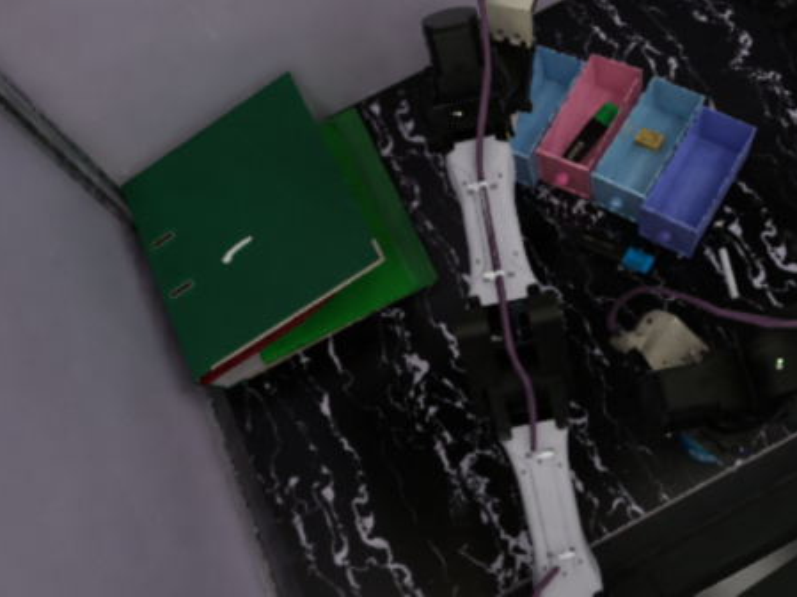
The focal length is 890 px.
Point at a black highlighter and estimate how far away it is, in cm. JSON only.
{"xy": [606, 251], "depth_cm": 114.4}
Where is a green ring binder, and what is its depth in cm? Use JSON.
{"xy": [293, 238], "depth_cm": 110.4}
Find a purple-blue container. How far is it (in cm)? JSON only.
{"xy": [703, 155], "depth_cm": 119.2}
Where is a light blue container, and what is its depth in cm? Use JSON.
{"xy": [613, 175], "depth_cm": 120.2}
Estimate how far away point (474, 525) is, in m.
1.045
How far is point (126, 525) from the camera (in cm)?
80.7
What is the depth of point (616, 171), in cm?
120.3
